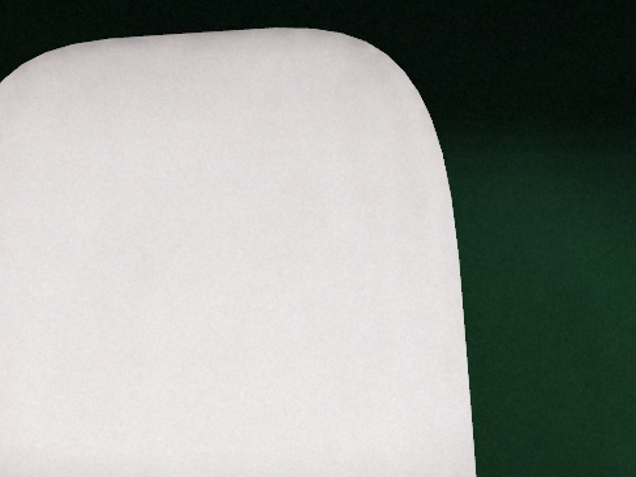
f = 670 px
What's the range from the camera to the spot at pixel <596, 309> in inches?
6.9 in
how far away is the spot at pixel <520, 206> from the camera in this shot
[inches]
7.0 in
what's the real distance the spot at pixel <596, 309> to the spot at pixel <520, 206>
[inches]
1.2 in
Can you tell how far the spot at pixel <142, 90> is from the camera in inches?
2.6 in
